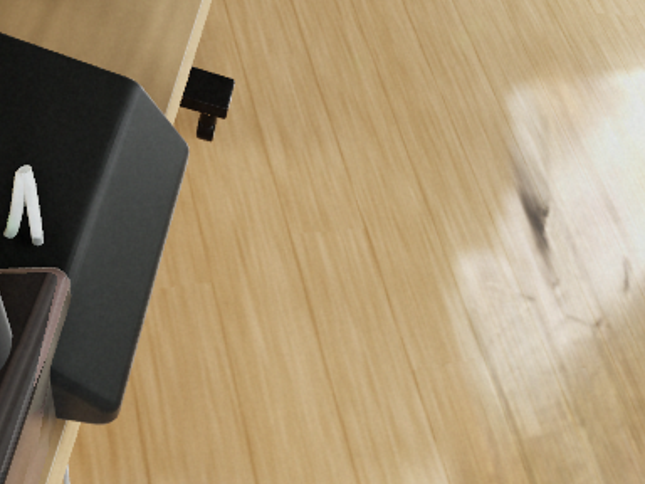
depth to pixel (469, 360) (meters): 1.18
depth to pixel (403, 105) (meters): 1.48
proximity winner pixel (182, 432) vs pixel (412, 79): pixel (182, 432)
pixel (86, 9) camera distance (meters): 0.37
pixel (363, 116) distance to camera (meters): 1.43
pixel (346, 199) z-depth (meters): 1.31
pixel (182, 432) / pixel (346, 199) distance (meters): 0.50
